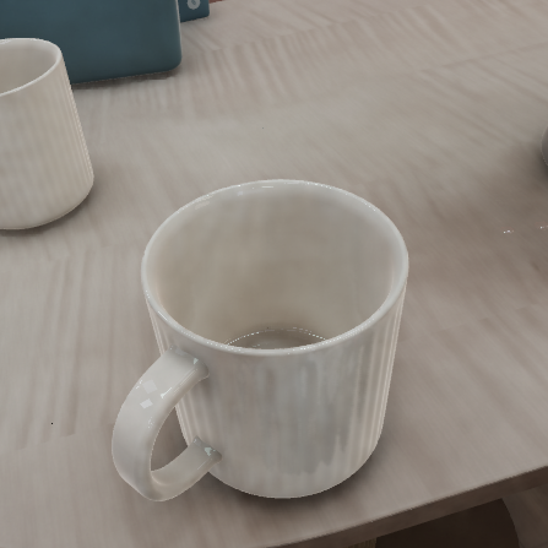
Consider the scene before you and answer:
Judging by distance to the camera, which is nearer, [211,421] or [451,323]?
[211,421]

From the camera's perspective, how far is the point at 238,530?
234mm

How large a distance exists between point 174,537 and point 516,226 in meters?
0.255

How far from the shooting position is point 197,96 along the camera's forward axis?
511 mm

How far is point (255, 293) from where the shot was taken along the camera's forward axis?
279mm

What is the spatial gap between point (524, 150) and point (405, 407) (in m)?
0.231

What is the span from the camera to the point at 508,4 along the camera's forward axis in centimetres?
61.5

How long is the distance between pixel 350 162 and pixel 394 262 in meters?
0.224

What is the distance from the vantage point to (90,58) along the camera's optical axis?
52.1cm

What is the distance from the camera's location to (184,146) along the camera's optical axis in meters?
0.451

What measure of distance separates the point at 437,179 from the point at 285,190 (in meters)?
0.189

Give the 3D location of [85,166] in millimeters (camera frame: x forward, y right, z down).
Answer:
(393, -126, -72)

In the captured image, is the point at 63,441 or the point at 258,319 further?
the point at 258,319

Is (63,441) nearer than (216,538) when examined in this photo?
No

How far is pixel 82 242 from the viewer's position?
371mm

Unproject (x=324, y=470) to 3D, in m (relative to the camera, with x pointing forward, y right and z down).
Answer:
(0.229, 0.018, 0.073)

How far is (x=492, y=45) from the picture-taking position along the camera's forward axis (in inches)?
21.52
